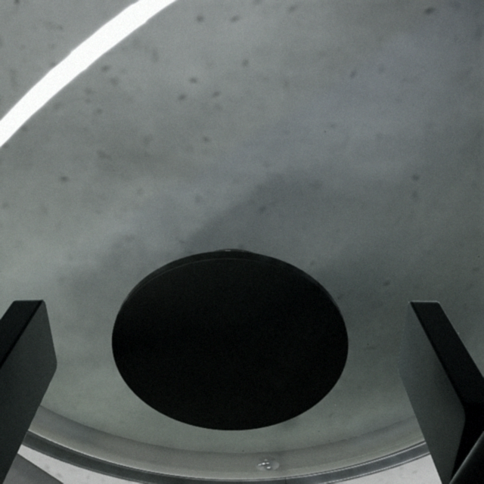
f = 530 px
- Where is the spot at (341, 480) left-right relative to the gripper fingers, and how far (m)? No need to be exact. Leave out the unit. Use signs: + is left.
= -0.05
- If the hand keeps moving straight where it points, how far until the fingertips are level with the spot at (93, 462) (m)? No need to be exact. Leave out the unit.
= 0.05
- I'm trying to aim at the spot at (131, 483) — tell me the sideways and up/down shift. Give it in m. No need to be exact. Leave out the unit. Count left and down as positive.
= [0.05, 0.15]
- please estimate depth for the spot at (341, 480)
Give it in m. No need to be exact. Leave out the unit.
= 0.24
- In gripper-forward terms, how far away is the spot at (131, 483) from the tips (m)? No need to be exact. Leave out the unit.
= 0.07
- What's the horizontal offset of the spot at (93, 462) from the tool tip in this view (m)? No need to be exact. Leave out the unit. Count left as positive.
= 0.06
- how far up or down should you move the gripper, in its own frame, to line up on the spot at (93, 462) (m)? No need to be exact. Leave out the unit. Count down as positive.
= 0.12
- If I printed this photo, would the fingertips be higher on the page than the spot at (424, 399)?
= yes
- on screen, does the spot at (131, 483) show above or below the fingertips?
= below
